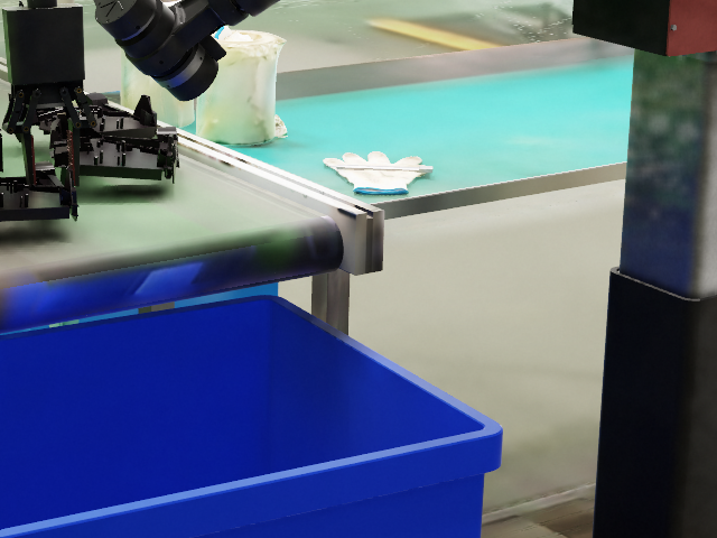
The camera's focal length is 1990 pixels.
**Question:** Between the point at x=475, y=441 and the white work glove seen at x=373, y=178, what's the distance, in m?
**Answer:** 0.69

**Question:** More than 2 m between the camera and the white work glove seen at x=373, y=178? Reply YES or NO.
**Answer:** YES.

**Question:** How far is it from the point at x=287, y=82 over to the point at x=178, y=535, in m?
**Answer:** 1.53

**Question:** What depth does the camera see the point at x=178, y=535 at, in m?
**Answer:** 2.06

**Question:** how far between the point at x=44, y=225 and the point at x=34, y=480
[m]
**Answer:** 0.33

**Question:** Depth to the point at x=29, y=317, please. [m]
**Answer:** 2.33

